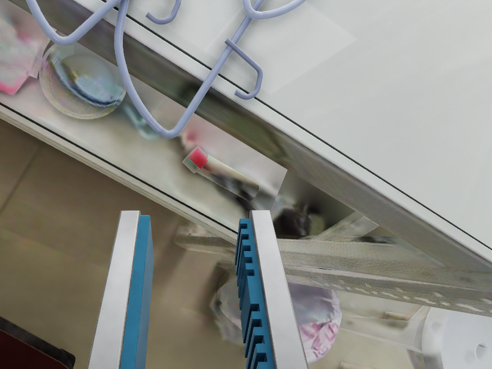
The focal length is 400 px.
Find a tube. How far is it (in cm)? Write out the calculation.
Position in the image: (240, 186)
Endpoints: (188, 155), (255, 196)
Apparent span = √((255 - 188)² + (196 - 155)²) = 79 px
Physical span ≈ 13.6 cm
Distance from the camera = focal length × physical span / apparent span = 400 × 13.6 / 79 = 68.9 cm
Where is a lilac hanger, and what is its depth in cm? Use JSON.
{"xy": [198, 96], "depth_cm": 24.2}
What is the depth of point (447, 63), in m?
0.321
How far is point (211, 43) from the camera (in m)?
0.256
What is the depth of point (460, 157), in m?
0.312
